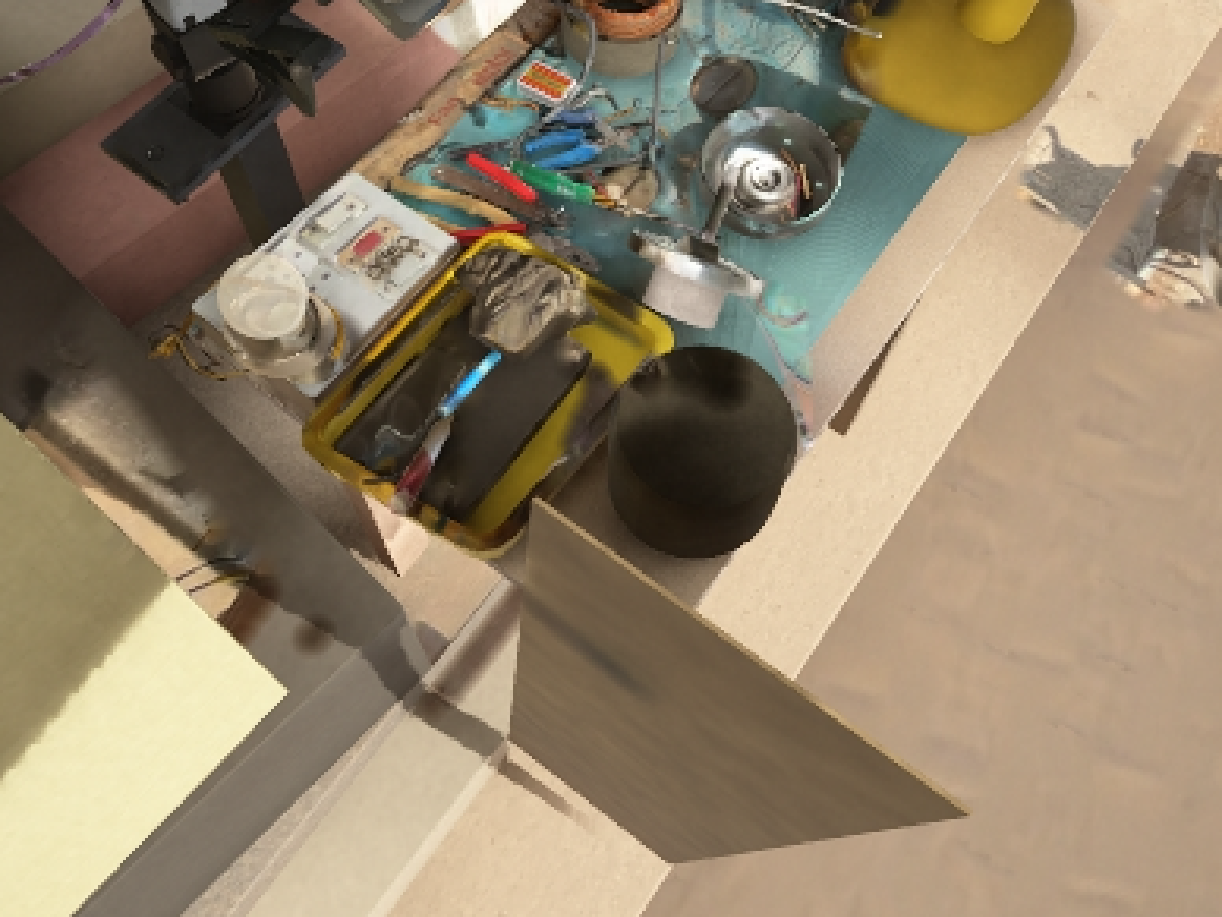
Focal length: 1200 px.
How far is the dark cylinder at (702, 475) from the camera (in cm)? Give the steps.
Real span ≈ 16.9 cm
Edge pixels: (702, 343), (702, 556)
Span in pixels = 556 - 343 = 213 px
Depth = focal length * real span / span in pixels = 1200 * 16.9 / 213 = 95.2 cm
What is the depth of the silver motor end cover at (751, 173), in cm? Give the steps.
Real span ≈ 13.7 cm
Edge pixels: (696, 173), (840, 173)
Span in pixels = 840 - 696 = 144 px
Depth = focal length * real span / span in pixels = 1200 * 13.7 / 144 = 114.2 cm
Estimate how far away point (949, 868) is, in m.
2.06
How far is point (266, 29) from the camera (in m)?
0.69
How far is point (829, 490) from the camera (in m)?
2.15
